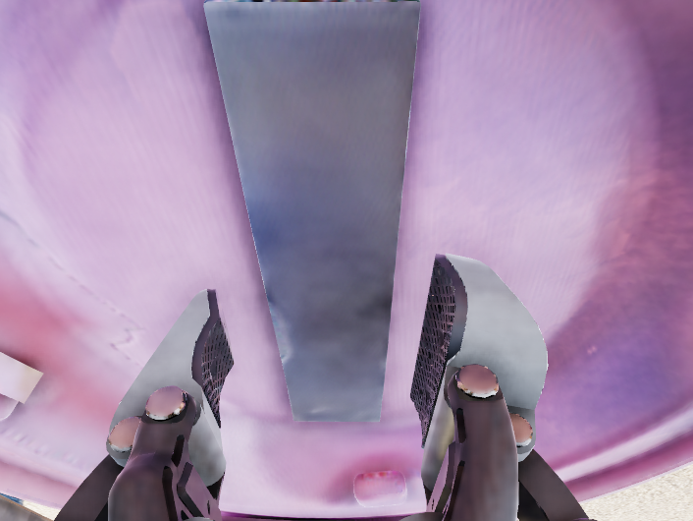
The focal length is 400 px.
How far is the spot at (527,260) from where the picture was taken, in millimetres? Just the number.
132

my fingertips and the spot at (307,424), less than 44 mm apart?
No.

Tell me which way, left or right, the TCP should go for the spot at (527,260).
right

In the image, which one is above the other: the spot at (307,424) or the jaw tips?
The jaw tips.

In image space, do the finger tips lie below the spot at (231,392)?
No.

